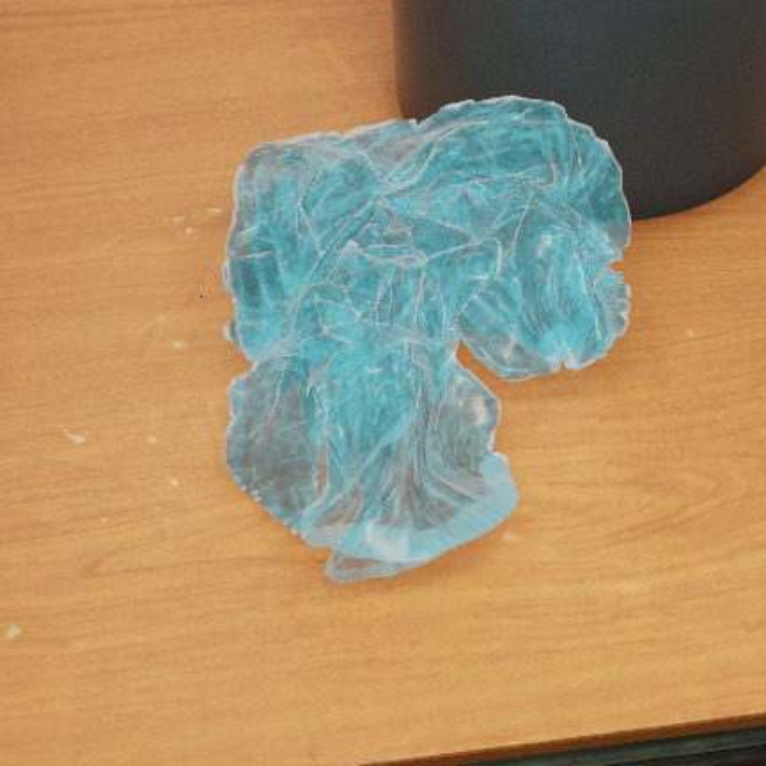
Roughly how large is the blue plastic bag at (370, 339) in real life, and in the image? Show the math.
Real size ≈ 17.0 cm
Edge pixels: (231, 342), (622, 336)
Size in pixels = sqrt((622 - 231)^2 + (342 - 336)^2) = 391 px
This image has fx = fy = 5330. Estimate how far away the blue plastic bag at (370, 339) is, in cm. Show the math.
Distance = focal length * real size / size in pixels = 5330 * 17.0 / 391 = 231.7 cm
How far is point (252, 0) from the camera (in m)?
2.56
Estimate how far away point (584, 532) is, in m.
2.32
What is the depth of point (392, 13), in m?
2.46
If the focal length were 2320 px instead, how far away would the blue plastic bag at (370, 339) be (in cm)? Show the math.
Distance = focal length * real size / size in pixels = 2320 * 17.0 / 391 = 100.9 cm
